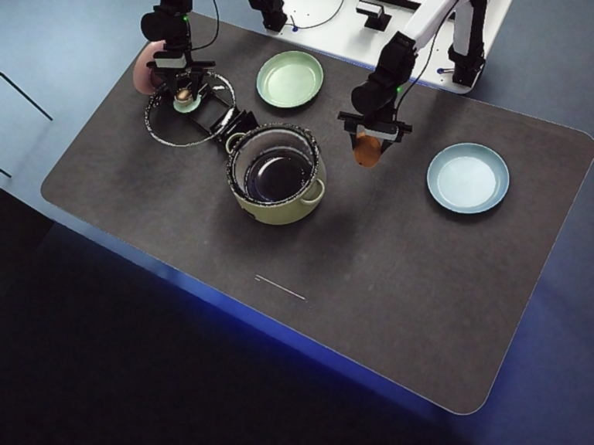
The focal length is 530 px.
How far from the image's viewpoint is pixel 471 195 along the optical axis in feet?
4.436

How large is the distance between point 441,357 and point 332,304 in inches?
11.08

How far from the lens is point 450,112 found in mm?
1455

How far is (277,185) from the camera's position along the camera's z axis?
1411 millimetres

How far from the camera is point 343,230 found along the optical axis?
1.384 m

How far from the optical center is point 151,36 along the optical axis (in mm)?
1188

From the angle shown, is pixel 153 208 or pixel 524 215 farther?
pixel 153 208

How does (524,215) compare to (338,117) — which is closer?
(338,117)

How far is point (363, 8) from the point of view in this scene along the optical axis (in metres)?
1.492

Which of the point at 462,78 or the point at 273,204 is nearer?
the point at 273,204

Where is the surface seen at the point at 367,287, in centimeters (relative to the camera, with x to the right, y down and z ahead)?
(17.4, 16.1, 131.7)

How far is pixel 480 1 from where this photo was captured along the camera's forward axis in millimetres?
1161

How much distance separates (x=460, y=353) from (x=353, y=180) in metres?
0.514

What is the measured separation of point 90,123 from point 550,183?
133.7 centimetres

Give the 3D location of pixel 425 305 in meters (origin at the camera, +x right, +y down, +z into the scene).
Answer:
(0.305, 0.198, 1.275)

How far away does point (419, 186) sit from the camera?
1391mm

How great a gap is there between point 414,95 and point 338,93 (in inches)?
8.52
